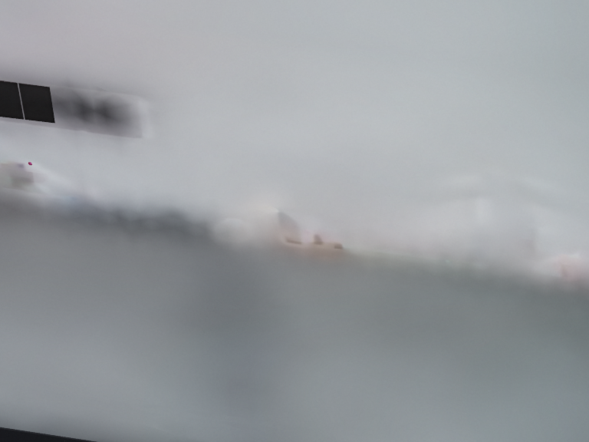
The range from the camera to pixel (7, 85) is 404 cm.
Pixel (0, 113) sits 410 cm from the camera.
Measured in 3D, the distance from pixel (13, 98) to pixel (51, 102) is 6 cm.
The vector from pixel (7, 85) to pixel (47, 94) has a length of 6 cm.
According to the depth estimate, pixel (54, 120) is 409 cm from the camera.
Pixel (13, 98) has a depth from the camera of 406 cm.
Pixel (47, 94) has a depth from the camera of 404 cm.
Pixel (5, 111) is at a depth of 409 cm.
